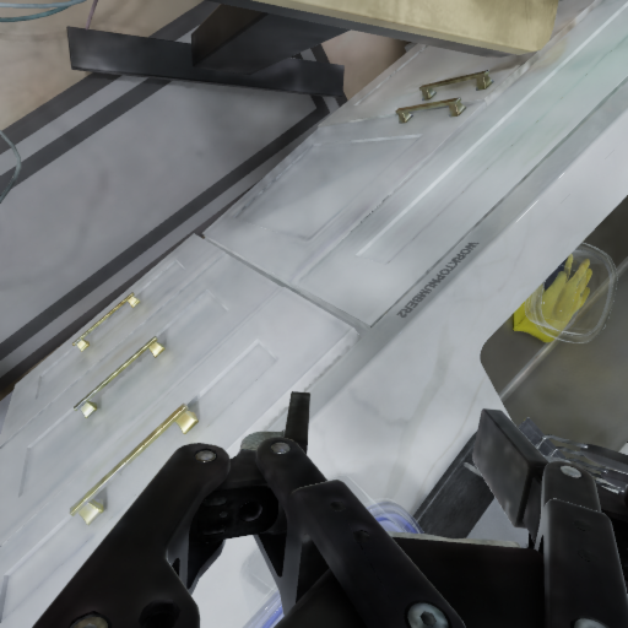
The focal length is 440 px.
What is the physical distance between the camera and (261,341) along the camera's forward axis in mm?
523

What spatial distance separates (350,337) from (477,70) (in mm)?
617

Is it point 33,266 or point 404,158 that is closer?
point 404,158

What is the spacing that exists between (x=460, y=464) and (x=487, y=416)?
337mm

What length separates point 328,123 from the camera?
108.4 centimetres

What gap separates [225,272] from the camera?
0.766m

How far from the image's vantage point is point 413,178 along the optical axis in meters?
0.624

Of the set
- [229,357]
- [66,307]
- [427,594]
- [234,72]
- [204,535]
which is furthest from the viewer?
[66,307]

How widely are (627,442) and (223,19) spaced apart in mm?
955

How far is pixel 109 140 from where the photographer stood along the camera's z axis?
1.040m

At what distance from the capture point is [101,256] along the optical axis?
1103mm

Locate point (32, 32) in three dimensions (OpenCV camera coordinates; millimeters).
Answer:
(-591, -591, 930)

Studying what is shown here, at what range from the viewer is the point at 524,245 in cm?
42.5

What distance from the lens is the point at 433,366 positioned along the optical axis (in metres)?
0.416

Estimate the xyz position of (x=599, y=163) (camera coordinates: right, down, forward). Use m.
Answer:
(0.283, -0.149, 0.440)

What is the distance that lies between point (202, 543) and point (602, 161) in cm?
50.3

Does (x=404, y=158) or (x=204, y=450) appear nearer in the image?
(x=204, y=450)
